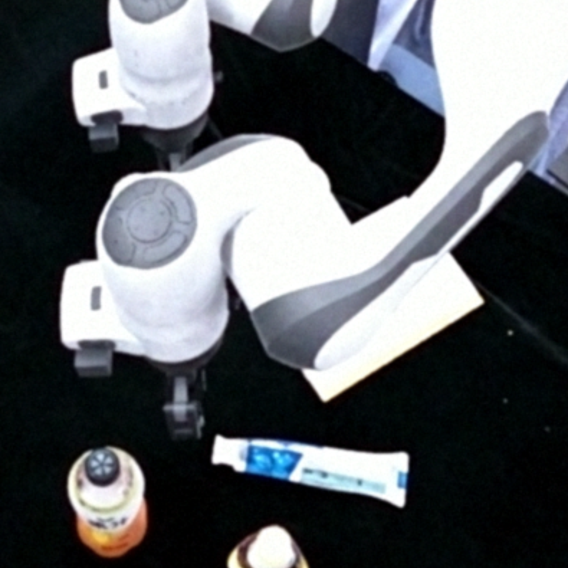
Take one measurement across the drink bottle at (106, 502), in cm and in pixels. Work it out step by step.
Actual size ~ 6.5 cm
Edges: (73, 505), (143, 500)
Size in the image = sqrt((143 - 73)**2 + (505 - 500)**2) = 70 px
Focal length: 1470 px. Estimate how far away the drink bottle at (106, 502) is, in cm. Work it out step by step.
Depth = focal length * actual size / size in the image = 1470 * 6.5 / 70 = 136.5 cm
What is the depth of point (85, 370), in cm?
116.4
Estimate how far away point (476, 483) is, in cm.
149.5
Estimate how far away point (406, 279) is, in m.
1.03
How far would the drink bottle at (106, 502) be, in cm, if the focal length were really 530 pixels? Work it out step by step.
Depth = focal length * actual size / size in the image = 530 * 6.5 / 70 = 49.2 cm
